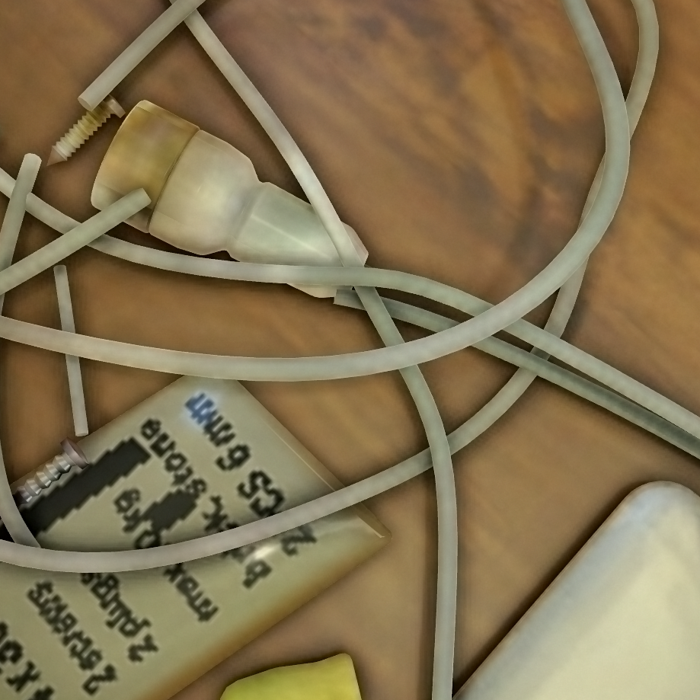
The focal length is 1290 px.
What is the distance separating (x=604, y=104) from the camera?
19.6 cm

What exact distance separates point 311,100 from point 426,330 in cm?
5.2

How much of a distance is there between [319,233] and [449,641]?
7.7 centimetres

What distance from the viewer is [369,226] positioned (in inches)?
10.04

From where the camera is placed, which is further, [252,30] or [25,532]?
[252,30]

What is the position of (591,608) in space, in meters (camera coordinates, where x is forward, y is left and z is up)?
(0.230, -0.043, -0.046)

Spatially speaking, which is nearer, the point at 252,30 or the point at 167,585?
the point at 167,585

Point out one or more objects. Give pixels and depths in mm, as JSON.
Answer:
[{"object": "screw", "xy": [59, 466], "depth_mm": 242}]

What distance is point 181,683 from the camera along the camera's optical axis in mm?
239

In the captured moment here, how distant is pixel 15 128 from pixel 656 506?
0.14m

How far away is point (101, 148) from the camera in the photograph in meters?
0.26

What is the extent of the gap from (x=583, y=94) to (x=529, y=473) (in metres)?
0.08

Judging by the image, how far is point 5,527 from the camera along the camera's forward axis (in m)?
0.24

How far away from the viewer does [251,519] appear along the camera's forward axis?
0.788ft

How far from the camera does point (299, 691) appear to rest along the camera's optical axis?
23.0 centimetres

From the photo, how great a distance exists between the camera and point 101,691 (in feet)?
0.77

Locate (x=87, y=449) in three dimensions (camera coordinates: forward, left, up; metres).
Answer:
(0.245, 0.050, -0.019)
